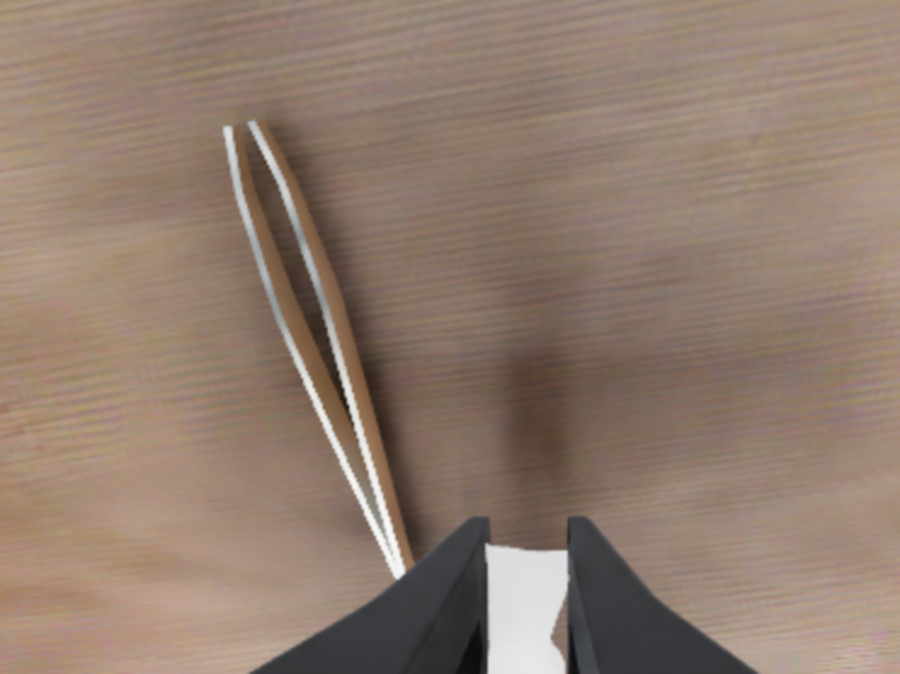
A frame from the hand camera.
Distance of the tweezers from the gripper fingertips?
About 0.024 metres
